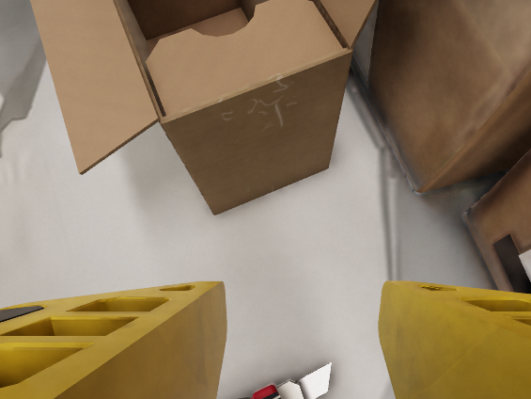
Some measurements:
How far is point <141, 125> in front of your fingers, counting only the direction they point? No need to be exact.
approximately 12cm
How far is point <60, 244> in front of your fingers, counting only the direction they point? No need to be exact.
approximately 22cm
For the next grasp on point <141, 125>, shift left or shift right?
left
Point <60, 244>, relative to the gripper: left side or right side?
left
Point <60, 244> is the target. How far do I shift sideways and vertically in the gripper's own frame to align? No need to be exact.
19cm to the left, then 8cm down
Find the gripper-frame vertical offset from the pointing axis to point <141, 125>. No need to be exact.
3cm up
